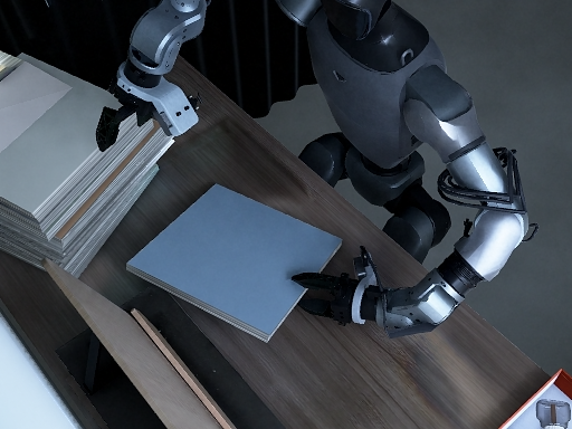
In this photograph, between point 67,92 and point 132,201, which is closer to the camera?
point 67,92

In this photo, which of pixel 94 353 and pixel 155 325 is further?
pixel 155 325

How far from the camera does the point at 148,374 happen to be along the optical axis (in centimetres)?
78.2

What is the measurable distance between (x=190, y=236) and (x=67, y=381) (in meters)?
0.293

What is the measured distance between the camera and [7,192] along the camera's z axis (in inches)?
39.39

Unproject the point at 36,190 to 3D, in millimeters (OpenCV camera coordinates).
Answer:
(-359, -35, 1002)

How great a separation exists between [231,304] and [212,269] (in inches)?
3.06

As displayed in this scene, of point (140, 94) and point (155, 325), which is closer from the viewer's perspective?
point (140, 94)

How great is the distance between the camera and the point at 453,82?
3.168 feet

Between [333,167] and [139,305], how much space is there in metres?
0.507

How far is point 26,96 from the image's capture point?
110.2 centimetres

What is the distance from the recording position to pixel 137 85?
907 mm

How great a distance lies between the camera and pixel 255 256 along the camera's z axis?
44.67 inches

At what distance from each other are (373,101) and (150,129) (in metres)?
0.382

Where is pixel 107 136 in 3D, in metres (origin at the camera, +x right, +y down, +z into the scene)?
(-0.238, -0.104, 0.933)

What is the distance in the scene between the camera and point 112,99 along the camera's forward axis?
110.7 cm

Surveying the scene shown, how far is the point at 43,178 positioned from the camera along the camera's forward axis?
1015 millimetres

